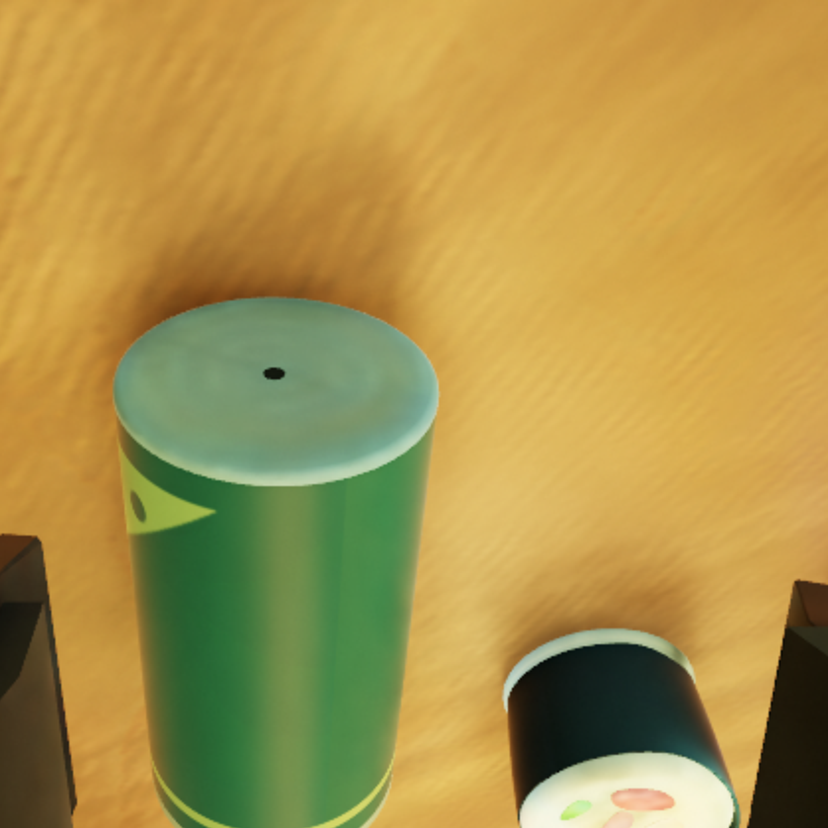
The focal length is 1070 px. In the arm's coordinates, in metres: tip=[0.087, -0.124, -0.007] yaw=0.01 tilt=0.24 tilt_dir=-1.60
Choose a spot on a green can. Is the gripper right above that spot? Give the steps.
Green can: at (321, 421)
Spot straight below the gripper: (388, 254)
Gap right in the picture: about -0.008 m
Gap up in the picture: about -0.006 m
Picture right, in the arm's axes = (cos(yaw), sin(yaw)) = (cos(0.01), sin(0.01)) = (1.000, 0.010)
Picture up, in the arm's axes = (-sin(yaw), cos(yaw)) = (-0.010, 1.000)
Move = gap right * picture right + gap up * picture up = -0.008 * (1.000, 0.010) + (-0.006) * (-0.010, 1.000) = (-0.008, -0.006) m
New position = tip + move = (0.087, -0.124) + (-0.008, -0.006) = (0.079, -0.130) m
Length of the move = sqrt((-0.008)^2 + (-0.006)^2) = 0.010 m
Lined up (within 0.02 m)? 0.010 < 0.02, so yes
